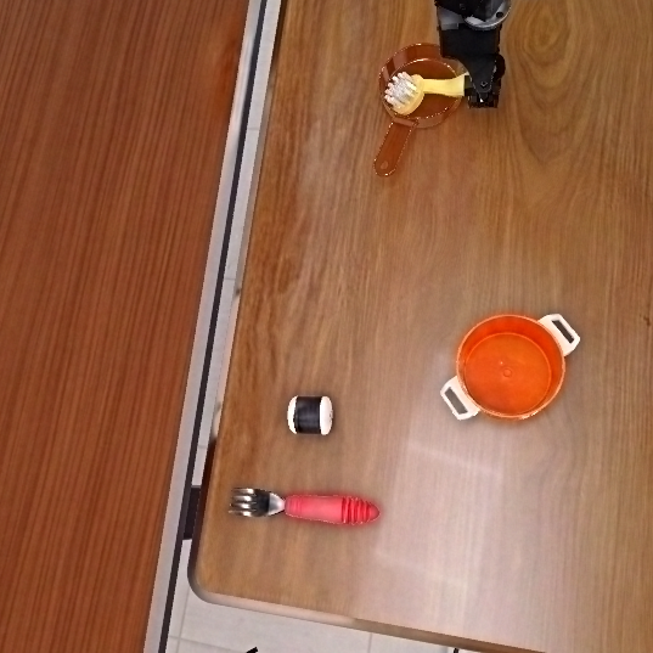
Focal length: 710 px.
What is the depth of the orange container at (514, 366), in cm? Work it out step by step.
Actual size ≈ 8.8 cm
Edge pixels: (510, 314), (510, 420)
Size in the image = 420 − 314 = 106 px
Distance = focal length × actual size ÷ size in the image = 710 × 8.8 ÷ 106 = 58.9 cm
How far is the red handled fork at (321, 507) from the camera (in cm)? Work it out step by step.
Actual size ≈ 11.1 cm
Edge pixels: (256, 503), (380, 512)
Size in the image = √((380 − 256)² + (512 − 503)²) = 124 px
Distance = focal length × actual size ÷ size in the image = 710 × 11.1 ÷ 124 = 63.6 cm
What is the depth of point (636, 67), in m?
0.67
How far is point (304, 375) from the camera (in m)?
0.66
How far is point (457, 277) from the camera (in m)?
0.65
